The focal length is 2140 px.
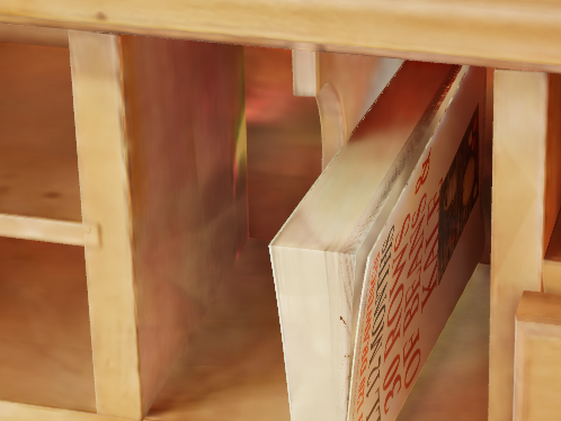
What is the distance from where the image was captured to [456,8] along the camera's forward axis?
1.970ft

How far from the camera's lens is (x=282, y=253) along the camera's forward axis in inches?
27.07

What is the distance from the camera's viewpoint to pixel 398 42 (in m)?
0.613

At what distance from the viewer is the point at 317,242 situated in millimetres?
687

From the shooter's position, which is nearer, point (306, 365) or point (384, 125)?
point (306, 365)

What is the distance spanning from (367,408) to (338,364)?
0.130ft

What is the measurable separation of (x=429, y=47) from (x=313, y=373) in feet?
0.467

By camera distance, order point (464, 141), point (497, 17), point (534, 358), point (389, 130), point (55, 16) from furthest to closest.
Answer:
point (464, 141) > point (389, 130) > point (534, 358) > point (55, 16) > point (497, 17)

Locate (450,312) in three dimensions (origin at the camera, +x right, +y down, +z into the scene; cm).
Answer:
(6.6, 4.0, 82.9)

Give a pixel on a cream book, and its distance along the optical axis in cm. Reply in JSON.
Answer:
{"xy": [346, 347], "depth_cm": 69.8}

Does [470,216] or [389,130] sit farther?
[470,216]

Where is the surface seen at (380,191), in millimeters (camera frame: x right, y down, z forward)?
(33, -6, 713)

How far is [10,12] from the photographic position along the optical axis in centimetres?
64.4

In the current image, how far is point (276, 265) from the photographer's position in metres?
0.691

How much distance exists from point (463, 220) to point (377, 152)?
104 millimetres

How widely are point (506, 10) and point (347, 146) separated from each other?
154mm

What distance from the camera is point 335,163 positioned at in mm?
732

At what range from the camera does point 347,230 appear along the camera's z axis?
2.271 ft
